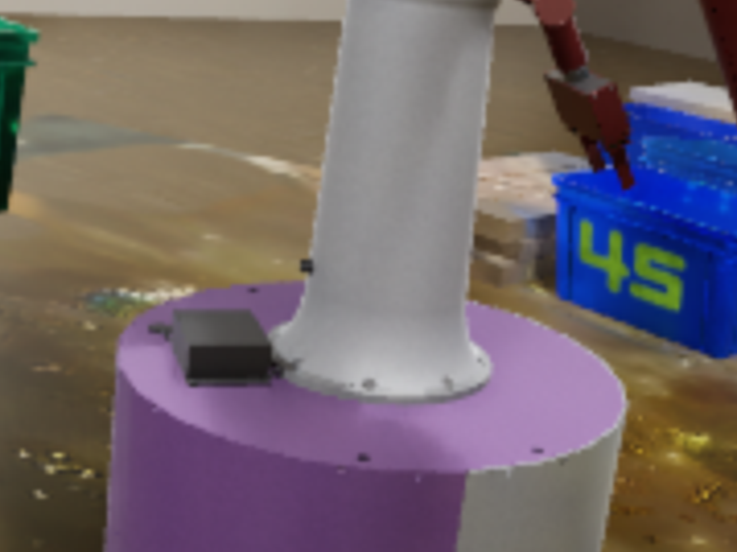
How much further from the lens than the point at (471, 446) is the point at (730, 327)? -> 1.26m
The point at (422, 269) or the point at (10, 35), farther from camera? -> the point at (10, 35)
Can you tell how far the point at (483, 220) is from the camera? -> 2.82m
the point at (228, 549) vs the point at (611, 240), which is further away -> the point at (611, 240)
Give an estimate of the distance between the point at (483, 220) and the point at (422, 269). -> 1.51m
